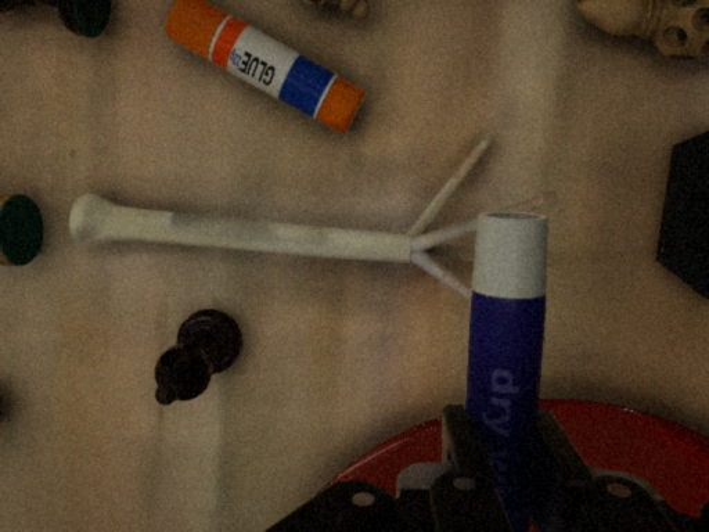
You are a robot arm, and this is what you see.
The blue marker at column 501, row 251 lies at a distance from the glue stick at column 258, row 68 of about 15 centimetres.
Out of the small white tripod at column 90, row 223 and the blue marker at column 501, row 251, the one further from the camera is the small white tripod.
The estimated depth of the glue stick at column 258, row 68 from the camera is 26 centimetres.
The z-distance from the camera to pixel column 514, row 9 is 27 centimetres.
Looking through the camera, pixel column 238, row 517 is about 31 centimetres away.
